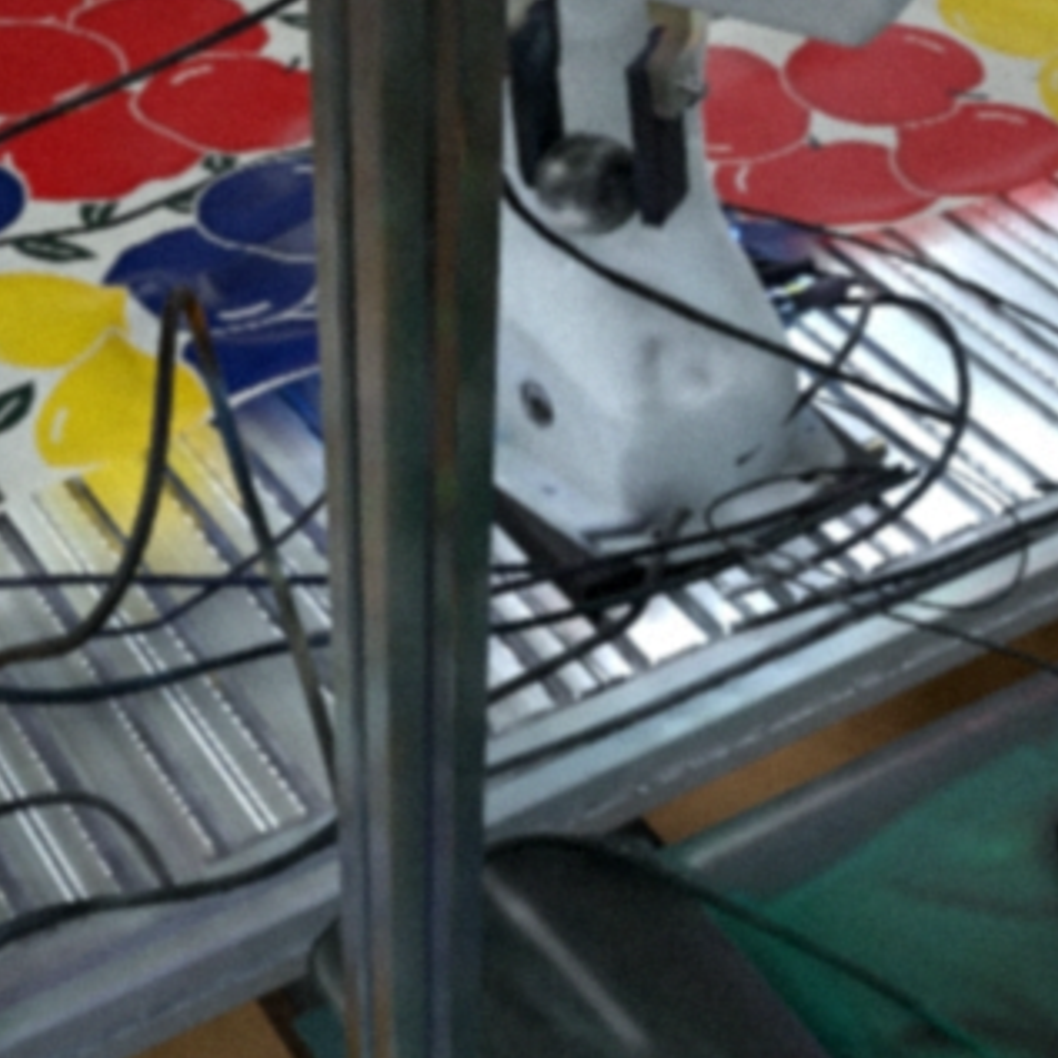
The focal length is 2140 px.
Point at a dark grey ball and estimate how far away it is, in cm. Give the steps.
Location: (575, 195)
Edges: (585, 133), (585, 232)
Size in pixels = 232 - 133 = 99 px
Real size ≈ 3.0 cm
Depth = focal length * real size / size in pixels = 2140 * 3.0 / 99 = 64.8 cm
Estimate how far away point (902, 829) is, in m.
0.912
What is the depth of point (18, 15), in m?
1.369
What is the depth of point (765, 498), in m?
0.975
